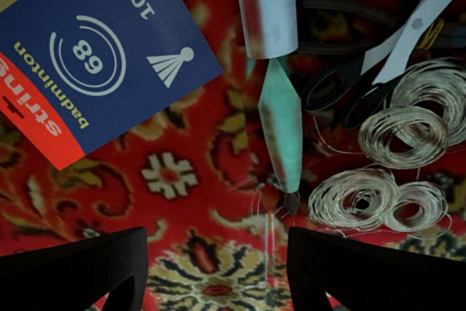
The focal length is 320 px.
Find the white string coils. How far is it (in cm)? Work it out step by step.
Pixel: (376, 206)
Opposite edges: (308, 199), (446, 202)
Size in pixels = √((446 − 308)² + (202 − 199)²) = 138 px
Physical size ≈ 10.1 cm
Distance = focal length × physical size ÷ size in pixels = 320 × 10.1 ÷ 138 = 23.4 cm
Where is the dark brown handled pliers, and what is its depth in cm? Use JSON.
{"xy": [379, 16], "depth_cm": 19.2}
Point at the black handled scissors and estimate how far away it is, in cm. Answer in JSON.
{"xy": [357, 62], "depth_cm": 20.1}
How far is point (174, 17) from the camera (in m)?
0.212
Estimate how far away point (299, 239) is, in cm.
7.8
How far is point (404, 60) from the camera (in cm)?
19.9
